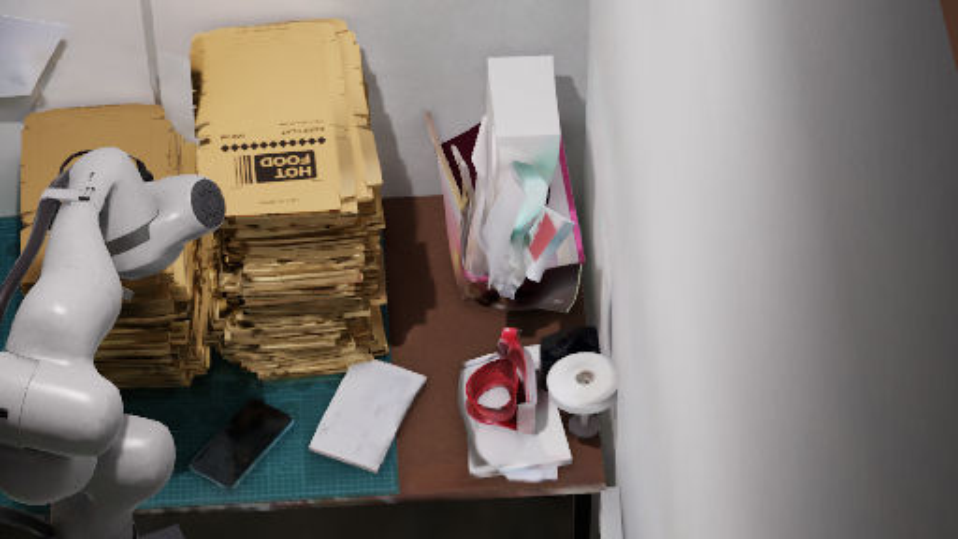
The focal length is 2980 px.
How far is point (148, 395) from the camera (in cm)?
453.4
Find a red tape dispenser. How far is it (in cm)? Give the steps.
Position in the image: (519, 358)
Edges: (501, 331), (501, 426)
Span in the image = 426 − 331 = 95 px
True span ≈ 14.8 cm
Distance from the camera = focal length × true span ÷ span in the image = 2980 × 14.8 ÷ 95 = 464.3 cm
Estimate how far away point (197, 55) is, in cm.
446.0
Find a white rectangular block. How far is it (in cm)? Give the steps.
Position in the image: (509, 195)
Edges: (501, 58), (521, 284)
Span in the image = √((521 − 501)² + (284 − 58)²) = 227 px
True span ≈ 35.1 cm
Distance from the camera = focal length × true span ÷ span in the image = 2980 × 35.1 ÷ 227 = 460.8 cm
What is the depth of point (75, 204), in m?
3.882
